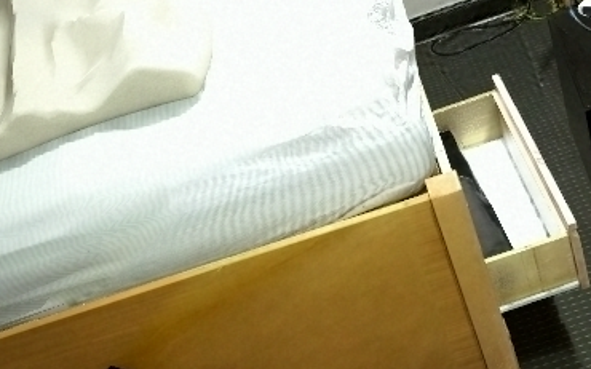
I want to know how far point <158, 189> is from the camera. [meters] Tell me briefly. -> Point <158, 189> lies at roughly 1.94 m from the camera.
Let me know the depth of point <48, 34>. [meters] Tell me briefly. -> From the viewpoint of this photo, point <48, 34> is 2.32 m away.
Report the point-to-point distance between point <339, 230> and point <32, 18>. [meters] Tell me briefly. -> Point <339, 230> and point <32, 18> are 0.96 m apart.
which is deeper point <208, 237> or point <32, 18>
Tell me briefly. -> Depth comparison of point <208, 237> and point <32, 18>: the farther is point <32, 18>.
